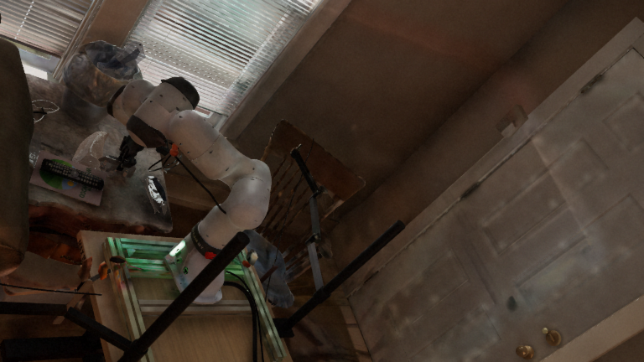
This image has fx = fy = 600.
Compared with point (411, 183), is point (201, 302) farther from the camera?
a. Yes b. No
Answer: b
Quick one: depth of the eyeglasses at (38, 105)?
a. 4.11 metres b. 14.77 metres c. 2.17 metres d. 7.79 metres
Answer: c
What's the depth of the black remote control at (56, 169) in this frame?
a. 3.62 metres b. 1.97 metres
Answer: b
